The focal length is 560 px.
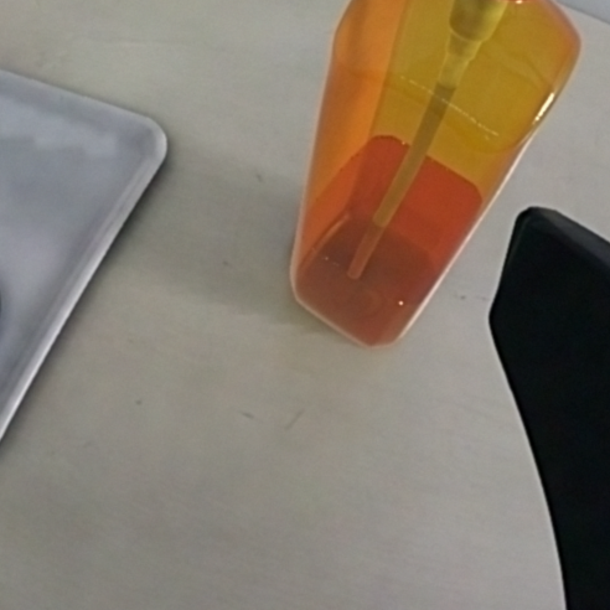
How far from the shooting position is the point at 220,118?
1.255ft

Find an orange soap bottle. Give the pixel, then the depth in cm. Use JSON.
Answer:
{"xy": [402, 158], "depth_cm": 17.7}

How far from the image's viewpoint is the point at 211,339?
31.6 centimetres

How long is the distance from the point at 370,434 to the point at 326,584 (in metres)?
0.085

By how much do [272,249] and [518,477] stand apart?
0.661ft

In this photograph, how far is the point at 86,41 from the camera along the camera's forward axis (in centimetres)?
40.4

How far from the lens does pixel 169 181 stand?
356 millimetres

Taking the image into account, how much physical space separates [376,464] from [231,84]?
11.30 inches

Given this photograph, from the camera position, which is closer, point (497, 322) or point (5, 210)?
point (497, 322)

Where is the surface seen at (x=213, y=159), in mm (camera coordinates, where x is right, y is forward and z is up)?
(-62, 367, 98)

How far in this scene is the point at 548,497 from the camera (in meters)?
0.068

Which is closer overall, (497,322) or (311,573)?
(497,322)

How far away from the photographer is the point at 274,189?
0.362 meters

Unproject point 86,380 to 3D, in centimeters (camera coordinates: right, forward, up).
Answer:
(-12.1, 29.7, -4.5)

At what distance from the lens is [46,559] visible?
255mm

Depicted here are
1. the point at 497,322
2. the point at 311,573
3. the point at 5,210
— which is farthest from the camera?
the point at 5,210

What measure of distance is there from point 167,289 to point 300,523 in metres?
0.153

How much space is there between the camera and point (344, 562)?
10.78 inches
